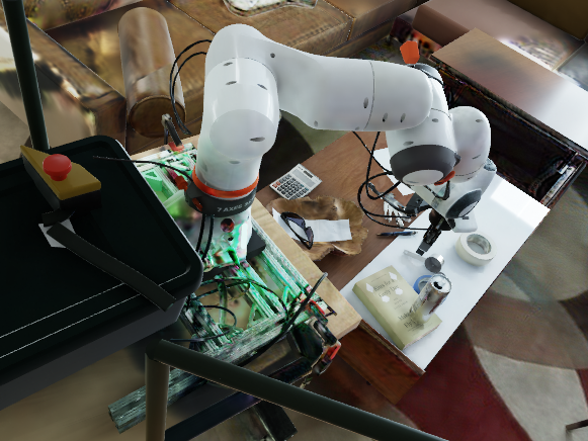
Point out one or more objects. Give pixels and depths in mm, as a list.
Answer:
- yellow-green book (393, 307): 1426 mm
- white paper slip (327, 232): 1566 mm
- speckled cylinder (435, 297): 1311 mm
- grey calculator (300, 177): 1699 mm

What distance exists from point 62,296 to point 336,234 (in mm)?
932

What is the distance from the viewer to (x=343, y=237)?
5.098 ft

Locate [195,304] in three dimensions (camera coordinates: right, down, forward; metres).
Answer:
(-0.175, 0.151, 0.954)

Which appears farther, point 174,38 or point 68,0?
point 174,38

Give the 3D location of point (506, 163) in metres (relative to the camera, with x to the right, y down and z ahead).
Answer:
(0.905, -0.243, 2.305)

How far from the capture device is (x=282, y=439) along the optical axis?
4.816 ft

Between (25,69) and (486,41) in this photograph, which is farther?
(486,41)

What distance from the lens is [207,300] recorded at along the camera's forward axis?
1007 mm

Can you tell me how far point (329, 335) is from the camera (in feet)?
3.188

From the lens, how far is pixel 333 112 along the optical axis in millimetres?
805

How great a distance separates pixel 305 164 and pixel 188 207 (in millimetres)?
864

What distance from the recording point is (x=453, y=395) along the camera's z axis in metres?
1.784

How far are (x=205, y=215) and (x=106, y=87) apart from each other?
0.901 m

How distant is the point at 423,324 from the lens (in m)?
1.412

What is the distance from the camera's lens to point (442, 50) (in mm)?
2145

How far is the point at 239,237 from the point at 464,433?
1.149m

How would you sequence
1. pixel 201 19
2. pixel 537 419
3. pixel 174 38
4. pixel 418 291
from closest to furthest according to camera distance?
pixel 418 291
pixel 537 419
pixel 174 38
pixel 201 19
